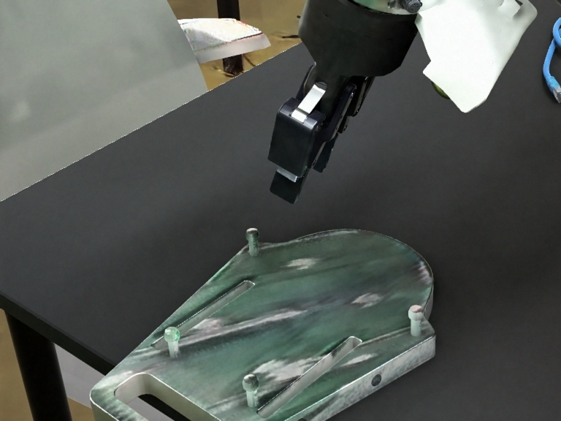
Estimate the true distance between the point at (475, 294) and the blue cord at (556, 89). Give it in millimeters. Digits only. -> 345
Relative to the camera, is the point at (16, 61) farther off than the point at (237, 86)? True or false? -> true
How much distance separates the camera from the blue cord at (556, 89) (millimeters)? Digits only. -> 1058
